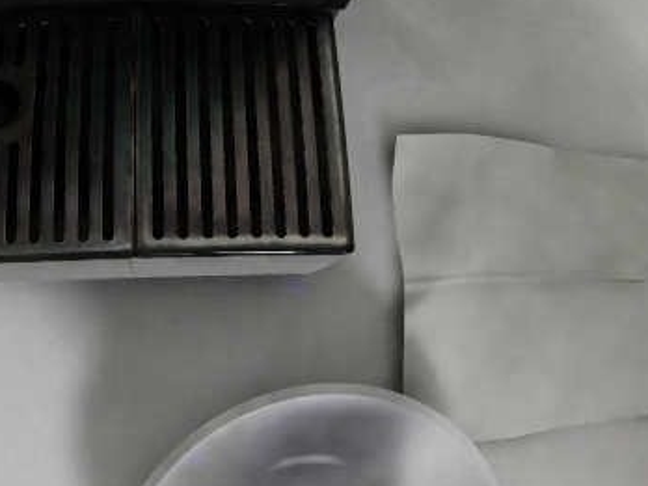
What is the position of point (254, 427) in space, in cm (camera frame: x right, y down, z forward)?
(-2.6, 6.9, 21.7)

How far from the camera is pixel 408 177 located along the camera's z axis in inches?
11.12

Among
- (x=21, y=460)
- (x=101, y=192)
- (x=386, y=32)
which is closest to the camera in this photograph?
(x=101, y=192)

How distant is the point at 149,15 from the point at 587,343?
0.852 feet

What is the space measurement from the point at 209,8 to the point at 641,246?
26.8 cm

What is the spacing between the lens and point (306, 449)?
0.23m

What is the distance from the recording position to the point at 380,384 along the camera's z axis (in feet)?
0.87

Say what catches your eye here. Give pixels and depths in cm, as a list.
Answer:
- napkin [593,269]: 30.3 cm

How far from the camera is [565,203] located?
307mm

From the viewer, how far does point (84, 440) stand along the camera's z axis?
22.6cm

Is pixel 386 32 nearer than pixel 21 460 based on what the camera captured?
No

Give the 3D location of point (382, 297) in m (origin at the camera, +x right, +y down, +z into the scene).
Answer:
(0.027, 0.024, 0.272)

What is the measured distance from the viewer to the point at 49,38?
0.18m

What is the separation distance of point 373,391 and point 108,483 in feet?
0.39

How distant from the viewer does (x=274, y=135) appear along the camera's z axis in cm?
19.9

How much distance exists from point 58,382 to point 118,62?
0.442 feet

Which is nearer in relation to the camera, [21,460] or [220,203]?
[220,203]

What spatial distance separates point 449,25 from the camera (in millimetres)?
312
